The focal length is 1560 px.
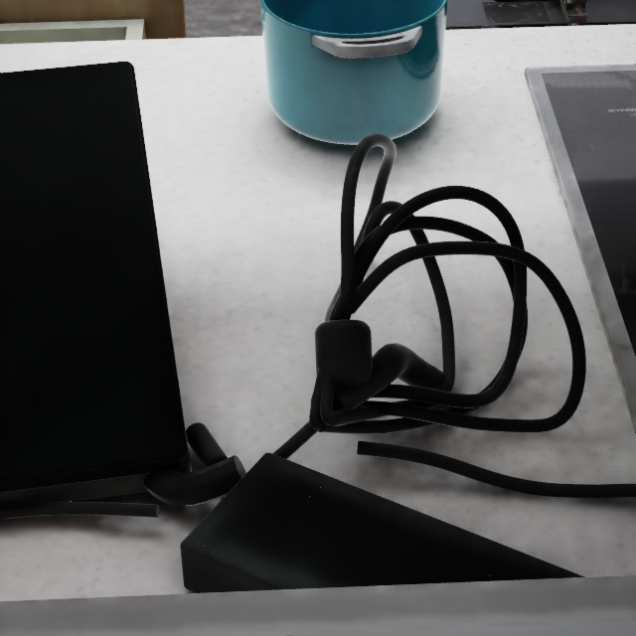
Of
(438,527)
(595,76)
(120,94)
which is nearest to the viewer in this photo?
(438,527)

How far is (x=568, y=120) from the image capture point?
0.967 m

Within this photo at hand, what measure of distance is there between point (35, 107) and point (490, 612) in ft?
1.316

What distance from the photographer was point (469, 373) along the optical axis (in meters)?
0.775

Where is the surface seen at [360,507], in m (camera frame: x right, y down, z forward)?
(0.018, 0.080, 0.659)

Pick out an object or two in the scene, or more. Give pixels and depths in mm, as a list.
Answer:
- coiled black cable (335,360): 703 mm

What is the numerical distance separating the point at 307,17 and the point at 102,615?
0.570 metres

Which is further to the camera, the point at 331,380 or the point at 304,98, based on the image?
the point at 304,98

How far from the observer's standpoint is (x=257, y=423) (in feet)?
2.447

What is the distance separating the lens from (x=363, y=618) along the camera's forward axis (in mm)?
512

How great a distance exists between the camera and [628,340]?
0.787 meters

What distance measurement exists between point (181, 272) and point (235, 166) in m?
0.114

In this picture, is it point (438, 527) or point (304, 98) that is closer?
point (438, 527)

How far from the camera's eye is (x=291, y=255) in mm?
860

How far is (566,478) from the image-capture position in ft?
2.336

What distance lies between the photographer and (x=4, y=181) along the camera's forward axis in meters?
0.769

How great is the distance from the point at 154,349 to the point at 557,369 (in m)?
0.203

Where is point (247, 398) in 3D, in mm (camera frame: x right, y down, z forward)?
(-34, 40, 761)
